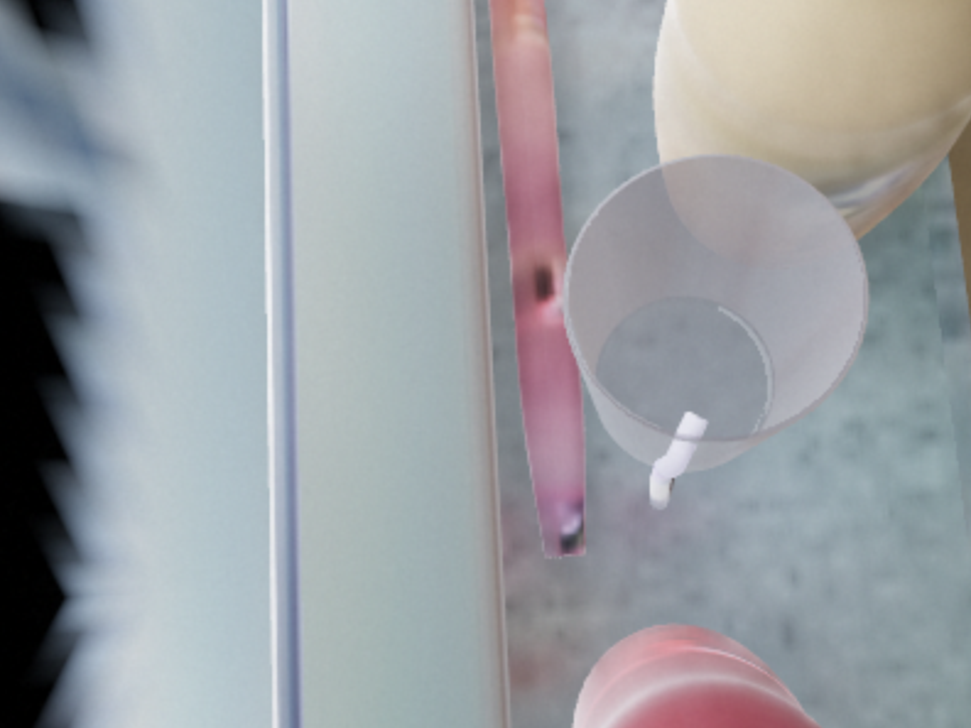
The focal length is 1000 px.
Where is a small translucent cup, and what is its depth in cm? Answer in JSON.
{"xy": [763, 283], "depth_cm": 21.7}
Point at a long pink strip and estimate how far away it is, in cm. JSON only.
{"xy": [511, 42], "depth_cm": 25.1}
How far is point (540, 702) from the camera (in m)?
0.239
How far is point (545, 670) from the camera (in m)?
0.240
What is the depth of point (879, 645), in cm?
23.0
